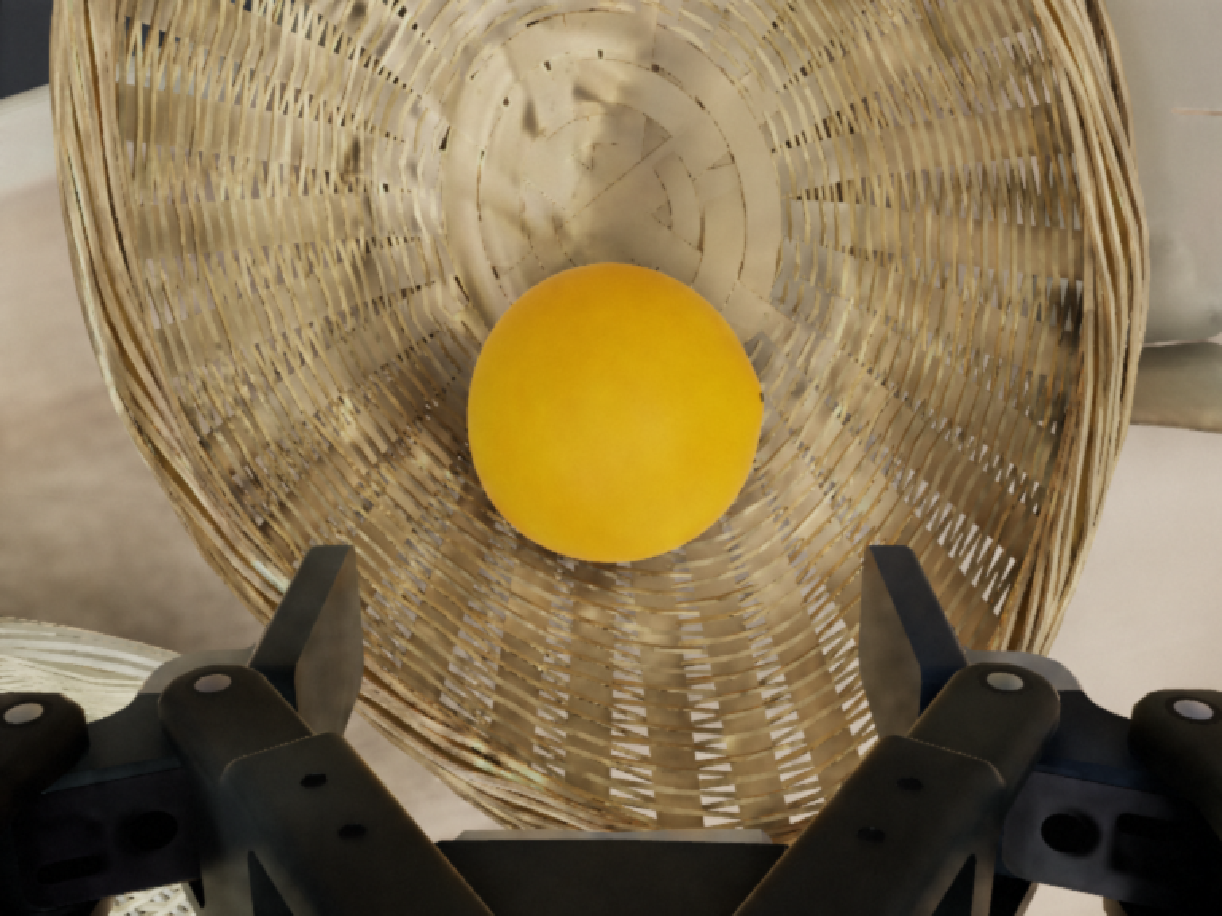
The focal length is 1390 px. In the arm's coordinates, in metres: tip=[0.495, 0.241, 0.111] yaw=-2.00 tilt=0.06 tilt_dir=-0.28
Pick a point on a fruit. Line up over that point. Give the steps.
Fruit: at (619, 411)
Spot straight below the gripper: (612, 492)
Offset right in the picture ~ 0.001 m
Offset up in the picture ~ 0.015 m
Picture right, in the arm's axes = (cos(yaw), sin(yaw)) = (cos(-2.00), sin(-2.00)) = (-0.416, -0.909)
Picture up, in the arm's axes = (-sin(yaw), cos(yaw)) = (0.909, -0.416)
Move = offset right * picture right + offset up * picture up = 0.001 * (-0.416, -0.909) + 0.015 * (0.909, -0.416) = (0.013, -0.007) m
New position = tip + move = (0.495, 0.241) + (0.013, -0.007) = (0.508, 0.234) m
Length of the move = sqrt(0.013**2 + (-0.007)**2) = 0.015 m
Lined up already (within 0.02 m)? 0.015 < 0.02, so yes
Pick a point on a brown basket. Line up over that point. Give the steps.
Brown basket: at (565, 202)
Spot straight below the gripper: (612, 492)
Offset right in the picture ~ -0.011 m
Offset up in the picture ~ 0.045 m
Picture right, in the arm's axes = (cos(yaw), sin(yaw)) = (cos(-2.00), sin(-2.00)) = (-0.416, -0.909)
Picture up, in the arm's axes = (-sin(yaw), cos(yaw)) = (0.909, -0.416)
Move = offset right * picture right + offset up * picture up = -0.011 * (-0.416, -0.909) + 0.045 * (0.909, -0.416) = (0.045, -0.009) m
New position = tip + move = (0.495, 0.241) + (0.045, -0.009) = (0.540, 0.232) m
Length of the move = sqrt(0.045**2 + (-0.009)**2) = 0.046 m
Lined up already (within 0.02 m)? 0.046 >= 0.02, so no
